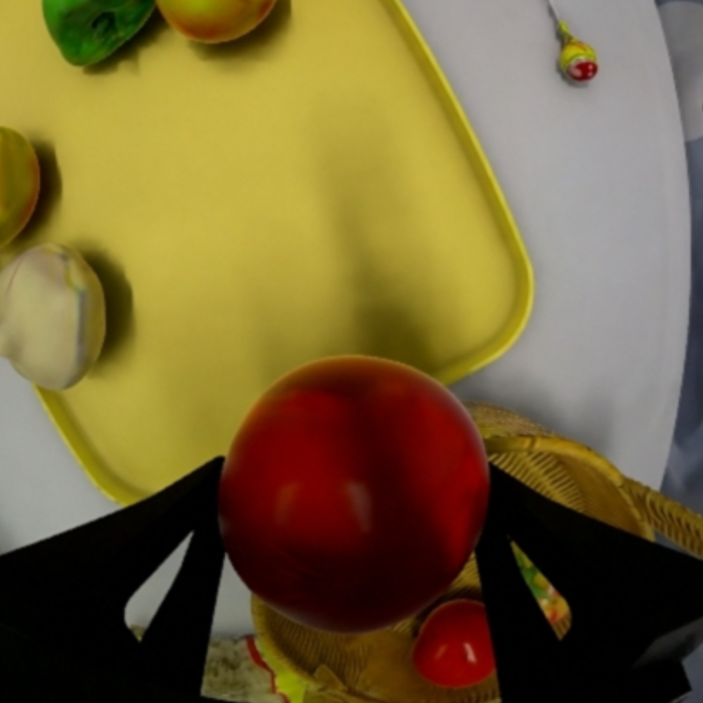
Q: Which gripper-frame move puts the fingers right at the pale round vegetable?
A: The gripper-frame move from the fingertips to the pale round vegetable is 14.6 cm left, 1.9 cm up and 5.1 cm forward.
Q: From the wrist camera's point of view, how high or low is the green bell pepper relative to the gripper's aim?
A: The gripper's vertical error to the green bell pepper, expressed in its own frame, is 17.2 cm up.
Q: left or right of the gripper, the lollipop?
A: To grasp the lollipop, the jaws have to slide right.
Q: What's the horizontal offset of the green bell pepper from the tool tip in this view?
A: For the fingers to line up with the green bell pepper, the hand should shift 13.5 cm left.
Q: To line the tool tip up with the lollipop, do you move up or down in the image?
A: To aim directly at the lollipop, the end effector must shift, in its own camera frame, up.
